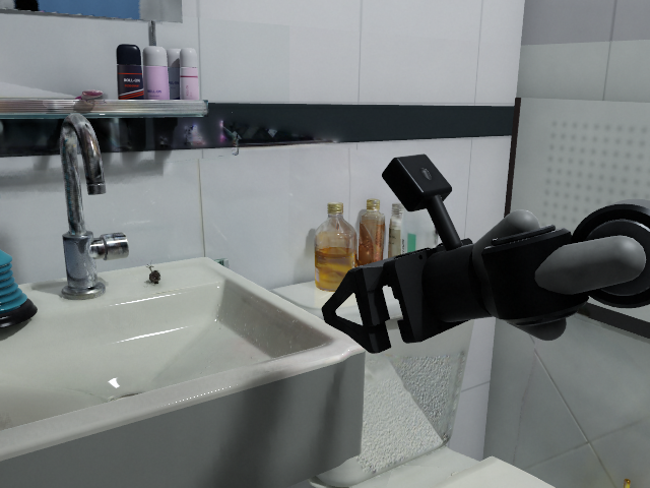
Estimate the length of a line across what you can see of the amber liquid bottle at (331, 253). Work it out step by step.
Actual size ≈ 7.5 cm
Endpoints: (314, 253), (357, 253)
Size in the image = 357 − 314 = 43 px
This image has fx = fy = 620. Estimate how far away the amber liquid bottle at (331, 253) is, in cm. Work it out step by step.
Distance from the camera = focal length × actual size / size in the image = 620 × 7.5 / 43 = 108.1 cm
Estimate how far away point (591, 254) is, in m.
0.363
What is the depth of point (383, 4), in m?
1.119
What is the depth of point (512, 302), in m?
0.388
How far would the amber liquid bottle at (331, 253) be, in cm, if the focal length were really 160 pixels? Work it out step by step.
Distance from the camera = focal length × actual size / size in the image = 160 × 7.5 / 43 = 27.9 cm
